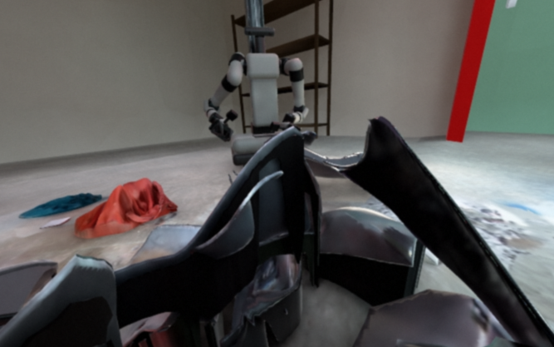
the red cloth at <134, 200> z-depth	64.5 centimetres.
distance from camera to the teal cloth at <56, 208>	74.9 centimetres.
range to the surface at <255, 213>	22.7 centimetres.
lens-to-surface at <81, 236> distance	57.3 centimetres.
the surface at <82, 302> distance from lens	9.1 centimetres.
